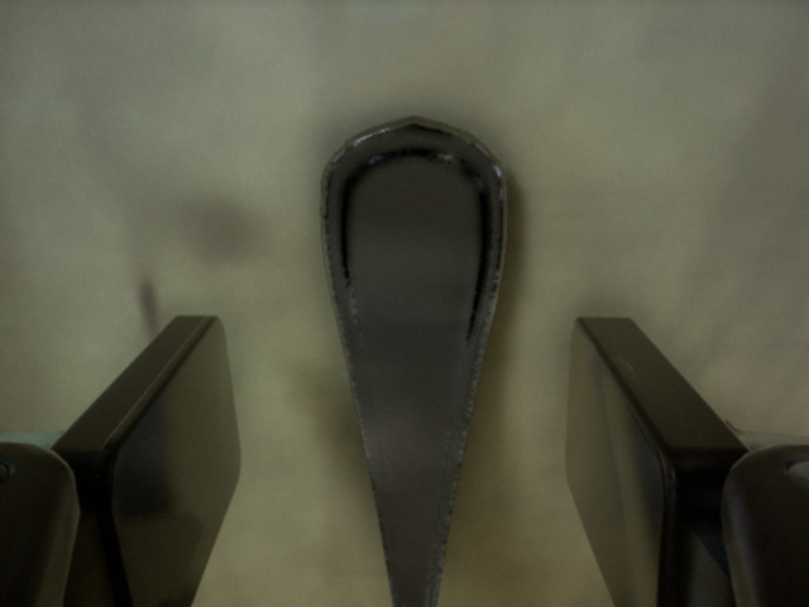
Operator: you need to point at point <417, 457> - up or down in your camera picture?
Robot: Down
